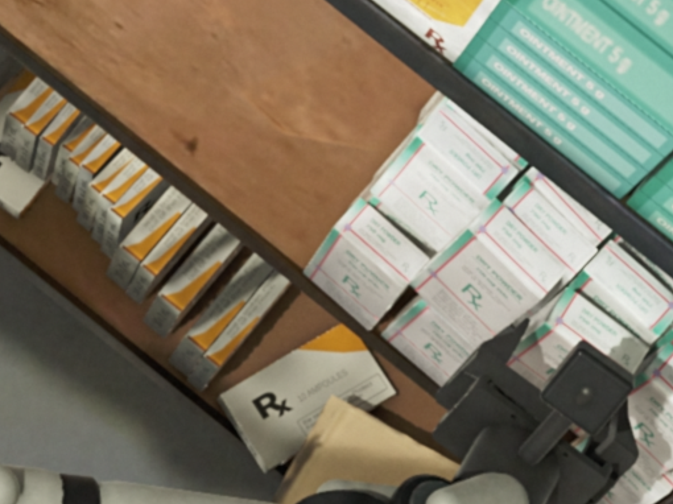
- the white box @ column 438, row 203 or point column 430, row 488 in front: point column 430, row 488
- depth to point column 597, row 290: 1.46m
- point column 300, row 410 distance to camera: 1.98m
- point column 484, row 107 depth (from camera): 1.30m
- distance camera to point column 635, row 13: 1.24m
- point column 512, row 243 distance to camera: 1.45m
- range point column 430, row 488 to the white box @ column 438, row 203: 0.27m
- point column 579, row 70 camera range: 1.23m
